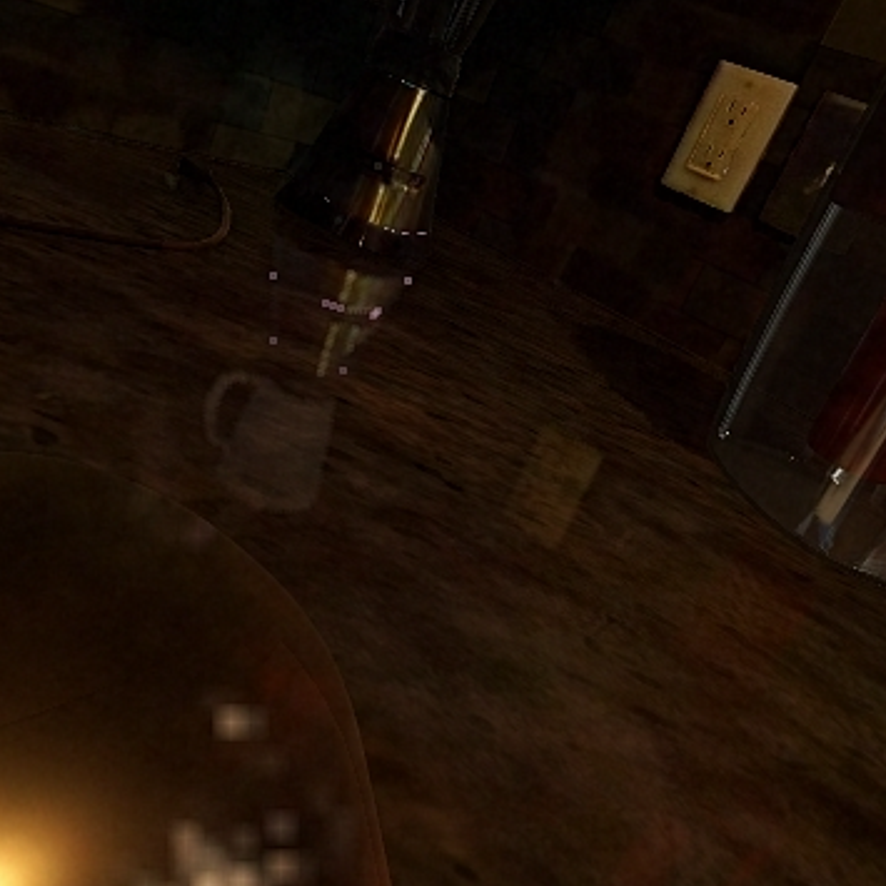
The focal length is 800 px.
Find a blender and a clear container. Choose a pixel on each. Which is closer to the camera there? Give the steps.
Blender: at (348, 193), depth ≈ 65.3 cm
Clear container: at (874, 433), depth ≈ 37.7 cm
Comparison: 37.7 < 65.3
Answer: clear container
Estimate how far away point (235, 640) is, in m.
0.084
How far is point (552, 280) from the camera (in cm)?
85.2
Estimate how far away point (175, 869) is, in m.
0.065
